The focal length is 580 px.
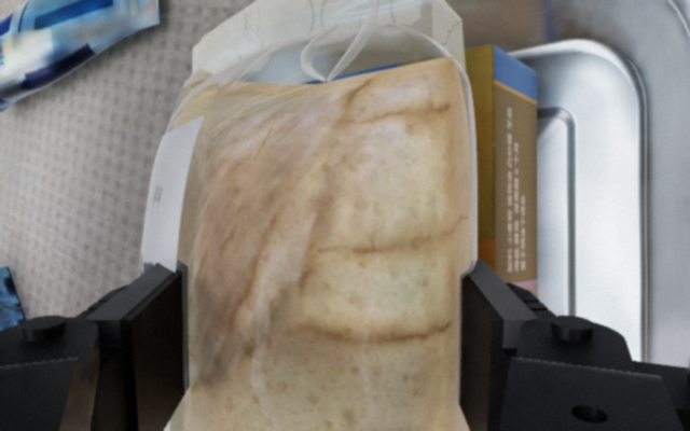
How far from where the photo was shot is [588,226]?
0.149m

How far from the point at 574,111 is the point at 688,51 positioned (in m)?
0.034

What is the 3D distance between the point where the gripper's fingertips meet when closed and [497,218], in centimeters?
5.0

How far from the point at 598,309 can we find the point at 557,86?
59 mm

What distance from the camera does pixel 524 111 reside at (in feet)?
0.489

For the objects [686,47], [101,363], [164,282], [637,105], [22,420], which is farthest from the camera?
[637,105]

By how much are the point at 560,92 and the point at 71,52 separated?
0.801ft

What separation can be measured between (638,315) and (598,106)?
5.3 centimetres

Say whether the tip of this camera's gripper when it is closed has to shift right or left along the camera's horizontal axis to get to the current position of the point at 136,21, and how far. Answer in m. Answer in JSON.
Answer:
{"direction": "left", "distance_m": 0.092}

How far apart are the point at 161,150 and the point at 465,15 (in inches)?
3.54

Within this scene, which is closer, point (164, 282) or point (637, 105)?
point (164, 282)

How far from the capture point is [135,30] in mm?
272

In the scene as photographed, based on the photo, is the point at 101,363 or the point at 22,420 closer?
the point at 22,420

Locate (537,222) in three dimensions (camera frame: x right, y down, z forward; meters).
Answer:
(0.052, 0.002, 0.157)

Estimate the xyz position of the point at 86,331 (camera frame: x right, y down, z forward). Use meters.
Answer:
(-0.032, 0.014, 0.071)

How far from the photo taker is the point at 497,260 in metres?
0.135

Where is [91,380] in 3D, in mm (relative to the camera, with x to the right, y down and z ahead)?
(-27, 18, 61)

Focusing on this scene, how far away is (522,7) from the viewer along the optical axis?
0.150m

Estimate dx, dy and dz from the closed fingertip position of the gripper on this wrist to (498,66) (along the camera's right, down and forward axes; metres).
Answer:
(0.041, -0.055, 0.025)

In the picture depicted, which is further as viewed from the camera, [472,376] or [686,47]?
[686,47]

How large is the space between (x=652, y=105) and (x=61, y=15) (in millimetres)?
273

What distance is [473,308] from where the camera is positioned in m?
0.089

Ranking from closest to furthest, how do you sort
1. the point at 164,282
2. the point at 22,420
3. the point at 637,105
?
1. the point at 22,420
2. the point at 164,282
3. the point at 637,105

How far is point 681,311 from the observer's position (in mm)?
124

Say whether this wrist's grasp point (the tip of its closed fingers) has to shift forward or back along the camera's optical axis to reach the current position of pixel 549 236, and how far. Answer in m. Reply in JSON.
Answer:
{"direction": "forward", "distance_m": 0.043}

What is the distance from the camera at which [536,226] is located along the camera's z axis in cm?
15.4

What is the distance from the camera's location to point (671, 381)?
0.069 metres
